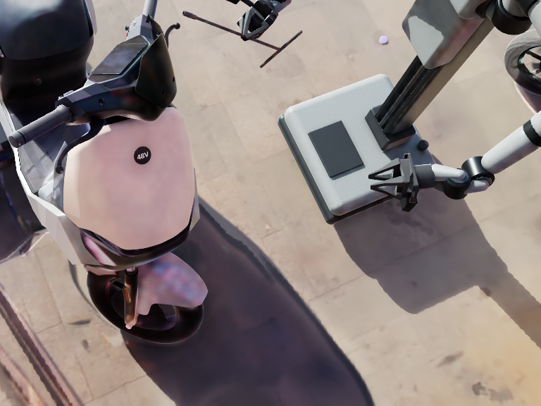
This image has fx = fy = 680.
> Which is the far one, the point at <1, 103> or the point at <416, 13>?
point at <1, 103>
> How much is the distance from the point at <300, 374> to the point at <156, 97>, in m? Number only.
1.32
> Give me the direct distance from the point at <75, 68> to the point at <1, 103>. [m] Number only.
0.28
